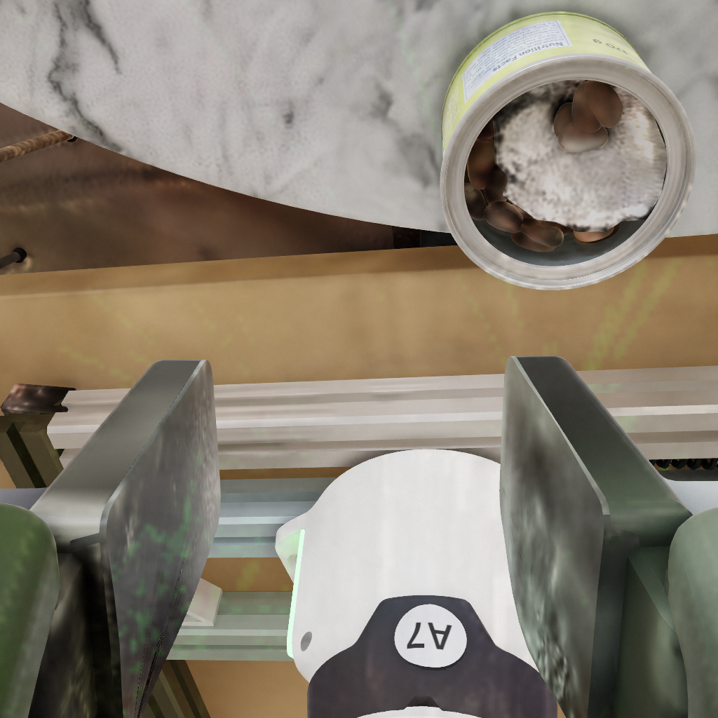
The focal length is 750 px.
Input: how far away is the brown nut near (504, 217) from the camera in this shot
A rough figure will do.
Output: approx. 29 centimeters
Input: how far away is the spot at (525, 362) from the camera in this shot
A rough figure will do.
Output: approx. 8 centimeters
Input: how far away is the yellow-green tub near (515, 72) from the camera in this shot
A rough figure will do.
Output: approx. 24 centimeters
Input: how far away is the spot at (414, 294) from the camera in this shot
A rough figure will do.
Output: approx. 40 centimeters
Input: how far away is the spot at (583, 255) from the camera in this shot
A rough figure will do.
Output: approx. 30 centimeters
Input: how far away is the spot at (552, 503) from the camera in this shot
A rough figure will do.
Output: approx. 7 centimeters
